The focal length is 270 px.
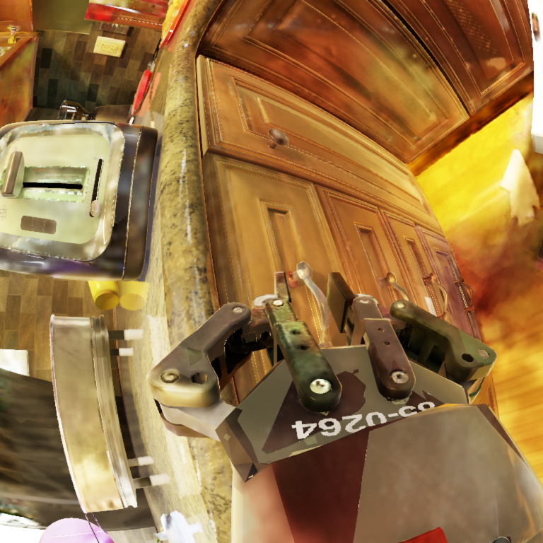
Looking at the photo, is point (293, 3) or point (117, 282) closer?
point (293, 3)

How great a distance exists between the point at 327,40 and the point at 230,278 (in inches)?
19.68

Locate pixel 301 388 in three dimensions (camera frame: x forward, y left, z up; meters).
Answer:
(0.072, -0.008, -0.033)

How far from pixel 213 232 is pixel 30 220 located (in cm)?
17.1

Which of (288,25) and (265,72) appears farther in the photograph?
(265,72)

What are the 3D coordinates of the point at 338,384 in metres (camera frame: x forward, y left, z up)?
(0.072, -0.019, -0.032)

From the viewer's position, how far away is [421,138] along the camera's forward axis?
691 mm

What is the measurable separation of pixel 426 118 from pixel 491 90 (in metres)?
0.25

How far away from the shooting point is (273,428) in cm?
6.4

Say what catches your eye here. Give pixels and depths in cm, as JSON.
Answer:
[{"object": "wooden cabinet", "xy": [432, 292], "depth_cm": 46.0}, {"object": "cabinet door", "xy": [322, 66], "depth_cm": 45.0}, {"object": "metal box", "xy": [78, 377], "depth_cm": 31.3}, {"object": "paper", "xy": [519, 176], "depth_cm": 57.3}]

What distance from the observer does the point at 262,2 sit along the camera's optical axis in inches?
11.75

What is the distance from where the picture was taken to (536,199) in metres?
0.53

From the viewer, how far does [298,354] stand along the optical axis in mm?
85

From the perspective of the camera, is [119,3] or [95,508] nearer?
[95,508]

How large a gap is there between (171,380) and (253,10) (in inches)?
20.89

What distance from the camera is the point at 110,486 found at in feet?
0.88

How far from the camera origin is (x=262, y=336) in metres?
0.13

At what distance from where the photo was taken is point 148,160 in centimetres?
22.3
